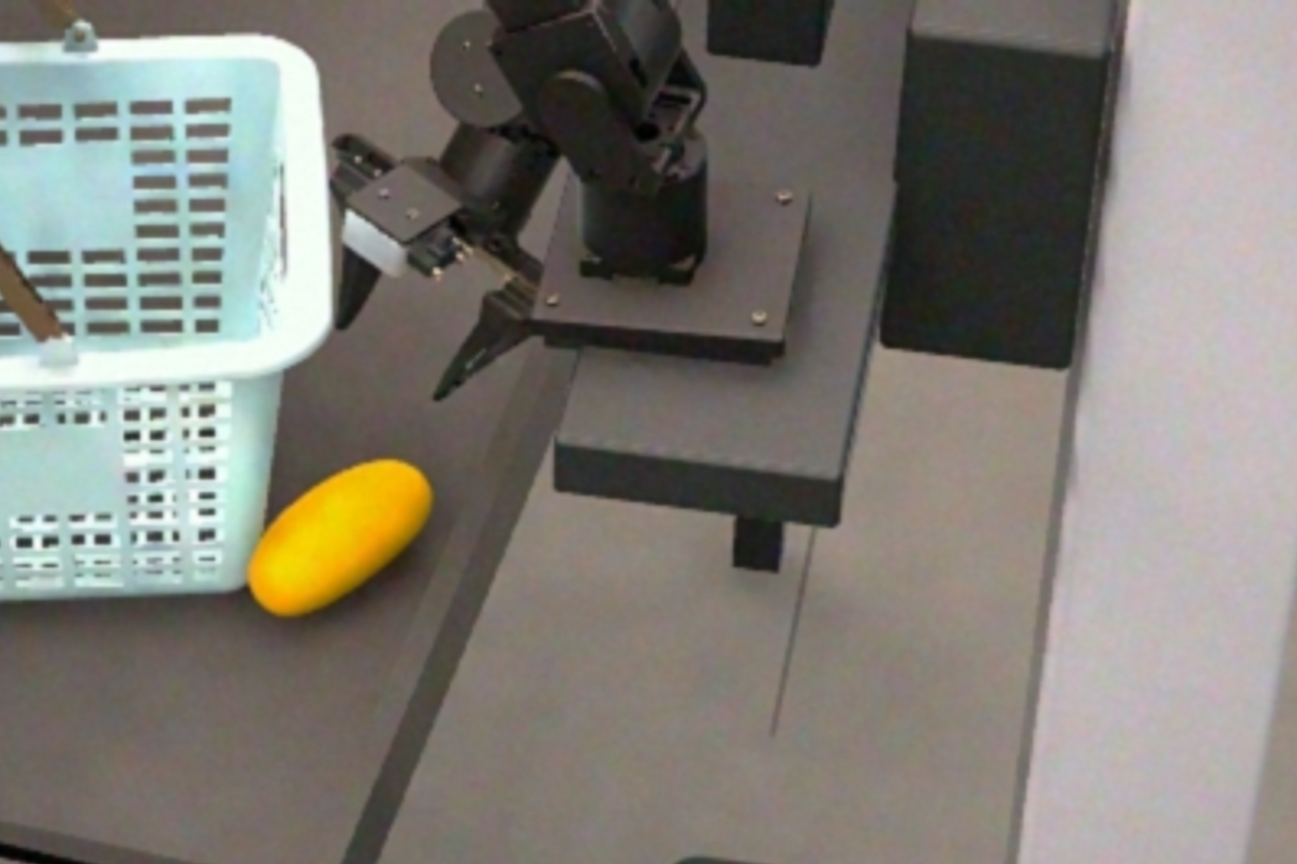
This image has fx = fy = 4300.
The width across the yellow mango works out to 0.06 metres.
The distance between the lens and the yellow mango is 2.29 metres.
